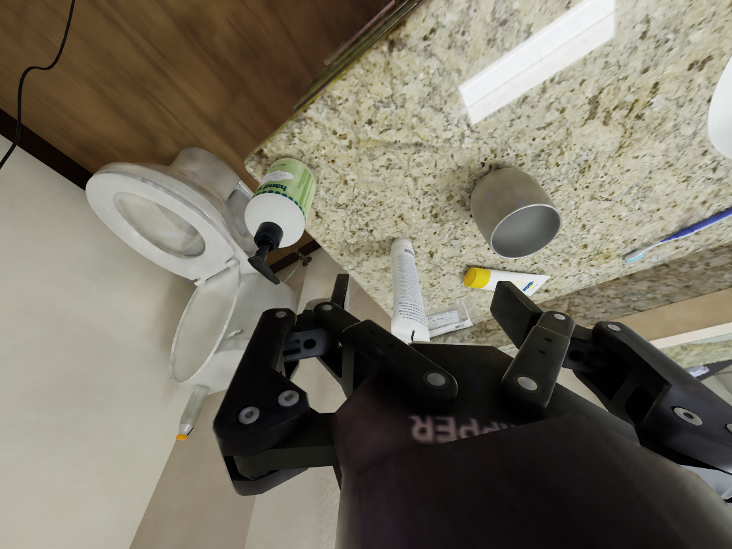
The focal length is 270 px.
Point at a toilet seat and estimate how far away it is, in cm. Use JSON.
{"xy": [127, 182], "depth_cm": 82.2}
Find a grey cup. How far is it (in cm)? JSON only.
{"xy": [519, 207], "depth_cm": 30.2}
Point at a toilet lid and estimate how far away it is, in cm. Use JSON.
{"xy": [214, 308], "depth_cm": 98.2}
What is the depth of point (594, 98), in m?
0.317
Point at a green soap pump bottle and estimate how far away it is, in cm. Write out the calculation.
Pixel: (281, 190)
Opposite edges: (256, 190), (308, 212)
Apparent span = sqrt((308 - 256)^2 + (212 - 190)^2) = 56 px
Actual span: about 6.3 cm
Distance = focal length * actual span / apparent span = 270 * 6.3 / 56 = 30.4 cm
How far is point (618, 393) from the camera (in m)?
0.101
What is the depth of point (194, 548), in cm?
75.5
